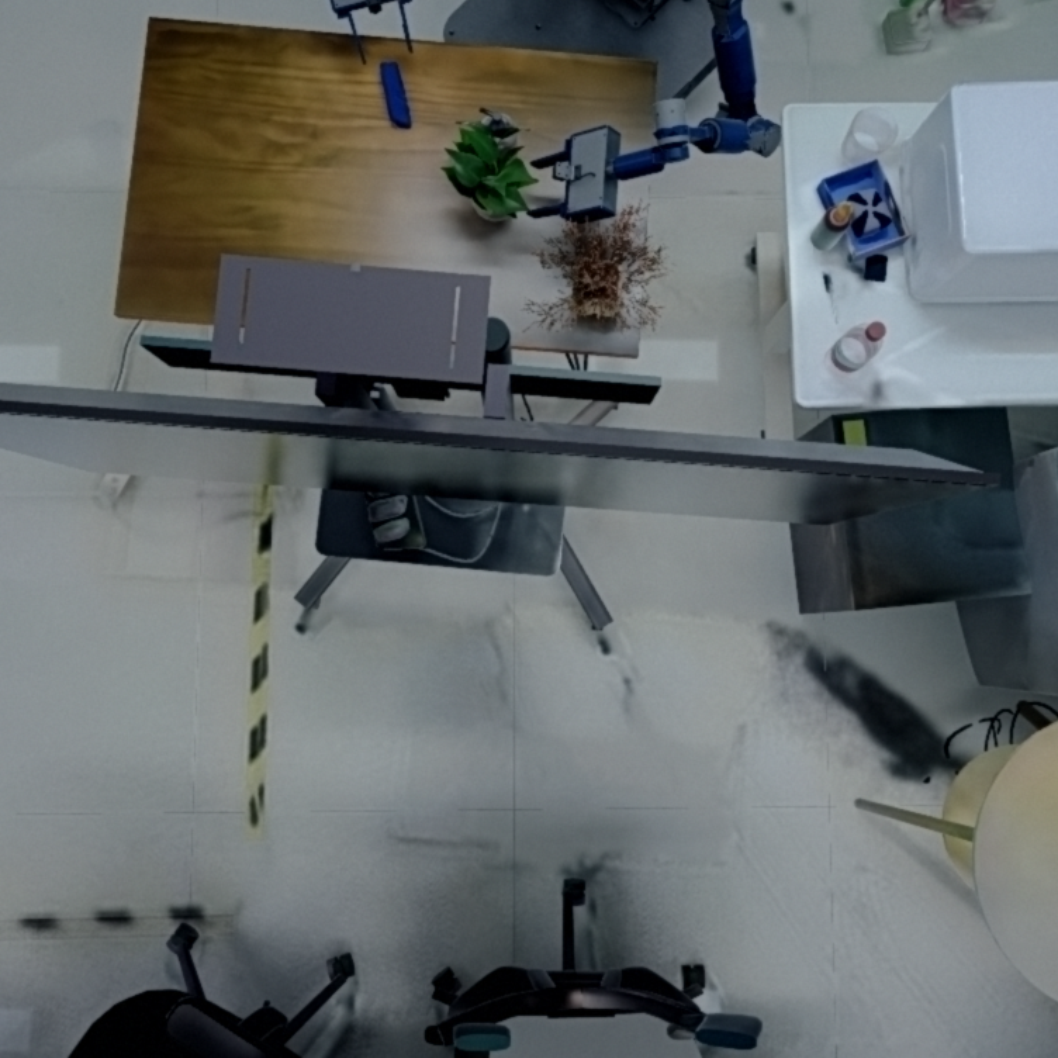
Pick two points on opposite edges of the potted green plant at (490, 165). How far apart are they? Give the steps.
True span: about 16.7 cm
Endpoints: (483, 217), (495, 129)
Span in the image = sqrt((495 - 483)^2 + (217 - 129)^2) = 89 px
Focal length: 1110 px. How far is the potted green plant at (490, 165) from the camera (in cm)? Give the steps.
Distance from the camera = focal length * true span / span in the image = 1110 * 16.7 / 89 = 208.3 cm
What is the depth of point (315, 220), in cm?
216.1
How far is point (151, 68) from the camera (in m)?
2.181
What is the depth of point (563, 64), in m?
2.212
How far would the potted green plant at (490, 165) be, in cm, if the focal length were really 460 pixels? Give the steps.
Distance from the camera = focal length * true span / span in the image = 460 * 16.7 / 89 = 86.3 cm
